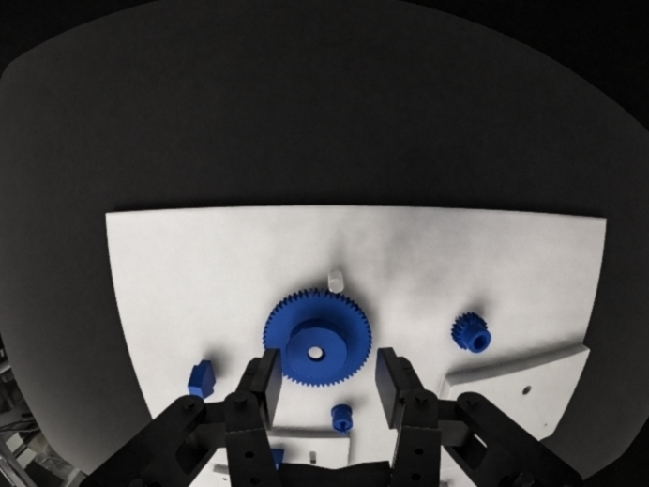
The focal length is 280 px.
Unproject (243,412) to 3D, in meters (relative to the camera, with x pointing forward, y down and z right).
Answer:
(0.080, 0.056, -0.027)

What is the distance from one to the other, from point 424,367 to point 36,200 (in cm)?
34.5

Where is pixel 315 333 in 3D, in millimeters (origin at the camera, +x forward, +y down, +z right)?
(140, 46, -5)

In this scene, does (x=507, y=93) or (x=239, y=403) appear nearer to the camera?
(x=239, y=403)

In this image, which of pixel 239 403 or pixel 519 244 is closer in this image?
pixel 239 403

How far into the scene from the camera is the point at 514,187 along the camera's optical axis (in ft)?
0.51

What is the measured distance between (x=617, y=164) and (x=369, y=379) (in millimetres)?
288

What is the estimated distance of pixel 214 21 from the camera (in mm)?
135

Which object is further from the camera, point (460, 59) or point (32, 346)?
point (32, 346)

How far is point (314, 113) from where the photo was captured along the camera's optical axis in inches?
5.81

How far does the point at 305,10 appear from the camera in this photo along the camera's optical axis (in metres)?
0.14

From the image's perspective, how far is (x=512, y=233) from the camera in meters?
0.15

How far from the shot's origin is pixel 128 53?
0.14m

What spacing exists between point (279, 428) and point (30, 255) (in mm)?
277

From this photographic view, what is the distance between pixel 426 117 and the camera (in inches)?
5.81

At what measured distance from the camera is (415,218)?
150 mm

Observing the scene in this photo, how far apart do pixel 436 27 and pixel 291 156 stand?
13.2 cm

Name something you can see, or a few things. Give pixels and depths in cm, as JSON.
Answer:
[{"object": "blue short cylinder", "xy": [339, 423], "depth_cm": 15.9}, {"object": "blue block", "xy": [202, 376], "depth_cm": 14.8}]
